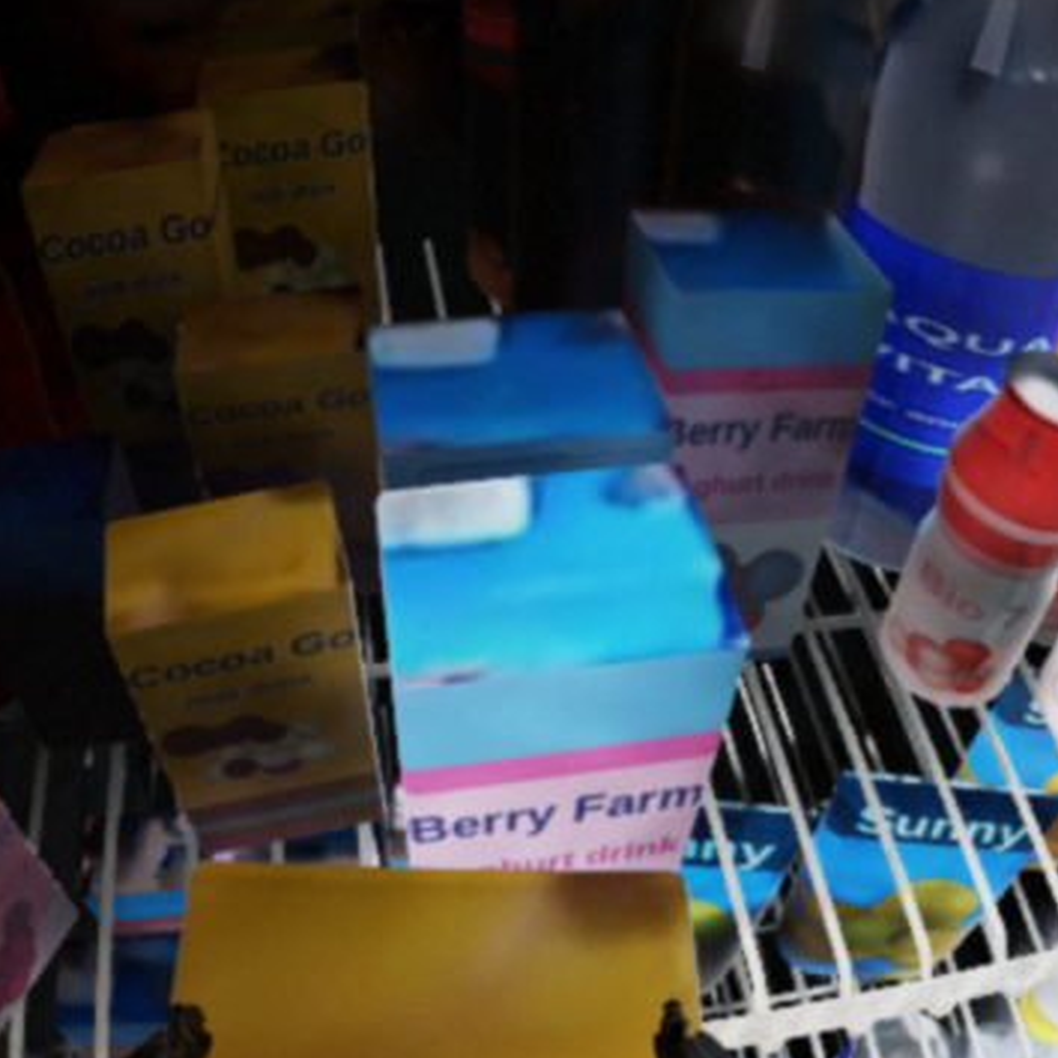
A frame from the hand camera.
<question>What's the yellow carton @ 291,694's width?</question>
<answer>About 2 inches.</answer>
